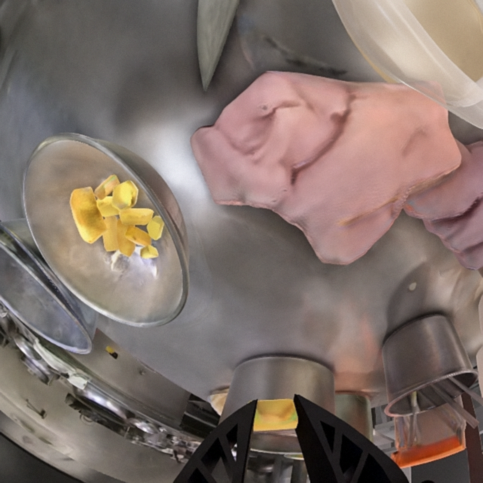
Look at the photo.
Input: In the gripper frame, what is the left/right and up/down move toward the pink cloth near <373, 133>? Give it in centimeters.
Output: Right 4.9 cm, up 11.8 cm
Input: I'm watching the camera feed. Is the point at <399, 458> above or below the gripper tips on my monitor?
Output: Below
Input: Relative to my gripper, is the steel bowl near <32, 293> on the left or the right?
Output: Left
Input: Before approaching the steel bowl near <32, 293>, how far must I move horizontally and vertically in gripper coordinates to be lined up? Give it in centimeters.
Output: Left 37.1 cm, down 6.2 cm
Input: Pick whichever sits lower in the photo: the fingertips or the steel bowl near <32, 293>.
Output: The fingertips
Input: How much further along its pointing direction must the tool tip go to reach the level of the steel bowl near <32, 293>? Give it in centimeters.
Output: 18.9 cm
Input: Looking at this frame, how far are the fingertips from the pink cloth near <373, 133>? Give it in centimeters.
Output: 13.3 cm
